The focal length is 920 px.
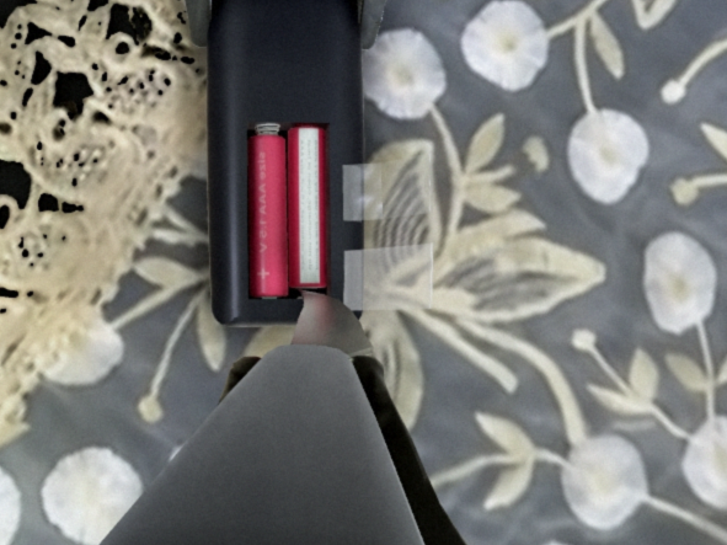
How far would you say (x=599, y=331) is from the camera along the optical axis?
0.280 meters

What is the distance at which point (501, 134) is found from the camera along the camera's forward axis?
0.913 feet

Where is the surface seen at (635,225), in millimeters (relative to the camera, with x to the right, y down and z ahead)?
(82, -14, 283)

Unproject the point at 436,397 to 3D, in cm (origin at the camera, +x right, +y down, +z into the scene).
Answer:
(2.1, 3.7, 27.1)

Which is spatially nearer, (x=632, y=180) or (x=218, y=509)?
(x=218, y=509)

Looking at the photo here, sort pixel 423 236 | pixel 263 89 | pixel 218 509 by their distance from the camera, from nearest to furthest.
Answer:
pixel 218 509 < pixel 263 89 < pixel 423 236

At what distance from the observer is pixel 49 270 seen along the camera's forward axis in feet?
0.841

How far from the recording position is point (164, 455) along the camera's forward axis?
0.848 ft

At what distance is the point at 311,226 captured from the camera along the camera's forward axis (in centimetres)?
24.5

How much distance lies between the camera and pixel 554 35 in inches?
11.12

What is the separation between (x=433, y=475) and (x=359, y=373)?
0.157 metres

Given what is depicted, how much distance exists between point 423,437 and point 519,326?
0.044 metres

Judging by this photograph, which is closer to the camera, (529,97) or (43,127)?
(43,127)

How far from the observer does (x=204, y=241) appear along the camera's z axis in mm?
263

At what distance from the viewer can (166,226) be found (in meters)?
0.262

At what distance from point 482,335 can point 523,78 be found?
0.078 metres
